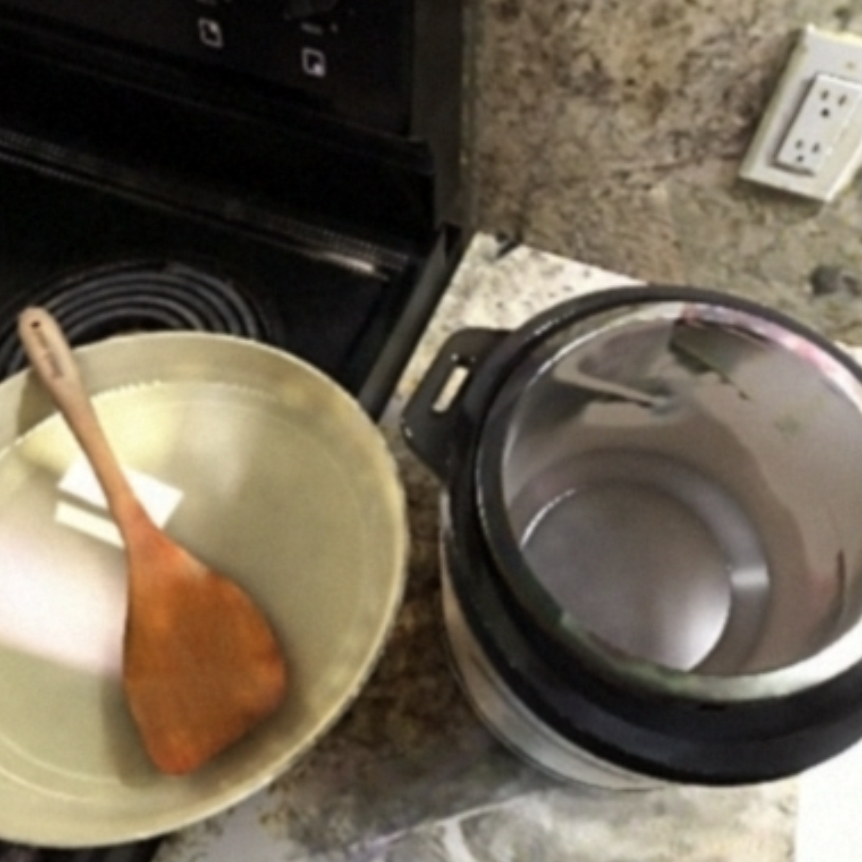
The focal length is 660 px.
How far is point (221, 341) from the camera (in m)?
0.44
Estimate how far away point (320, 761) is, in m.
0.42
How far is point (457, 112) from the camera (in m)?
0.52
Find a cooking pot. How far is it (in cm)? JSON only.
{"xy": [658, 493], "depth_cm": 49.0}
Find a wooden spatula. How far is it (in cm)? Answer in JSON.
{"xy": [196, 656], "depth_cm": 37.7}
